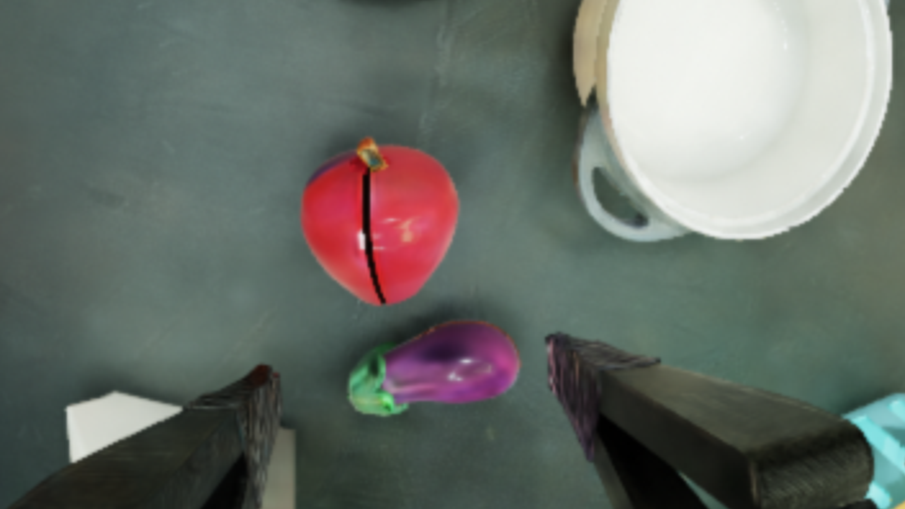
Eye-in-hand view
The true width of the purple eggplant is 2.8 centimetres.
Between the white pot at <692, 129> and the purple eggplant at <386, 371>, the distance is 15.9 centimetres.
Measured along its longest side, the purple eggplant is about 6.9 centimetres.
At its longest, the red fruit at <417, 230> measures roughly 4.8 centimetres.
